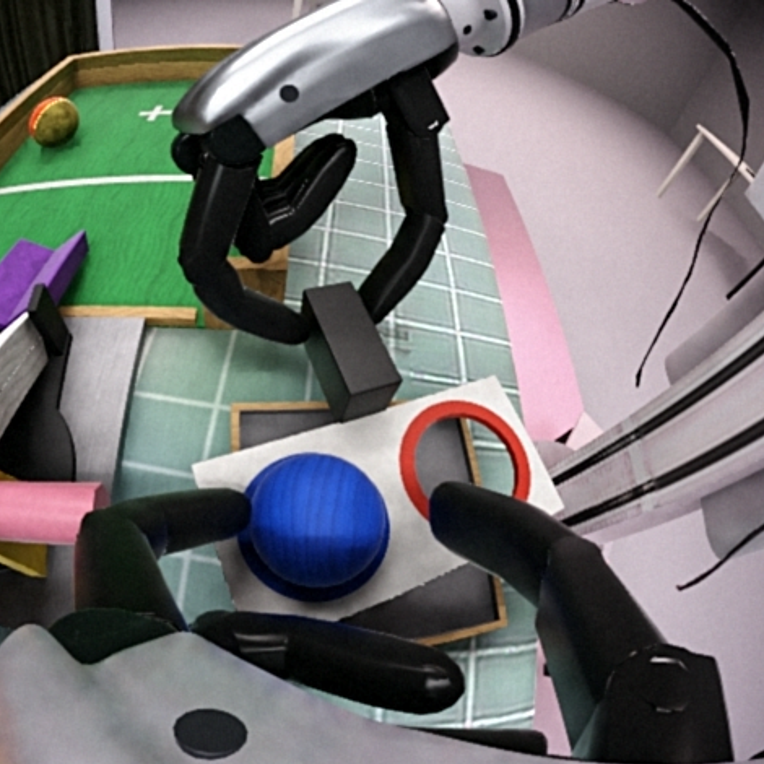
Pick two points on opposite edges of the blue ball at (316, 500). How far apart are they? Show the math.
True span ≈ 3.9 cm
Endpoints: (316, 453), (316, 586)
Apparent span = 586 − 453 = 133 px
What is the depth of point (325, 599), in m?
0.121
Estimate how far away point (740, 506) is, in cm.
19.5
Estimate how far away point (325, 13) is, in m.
0.089
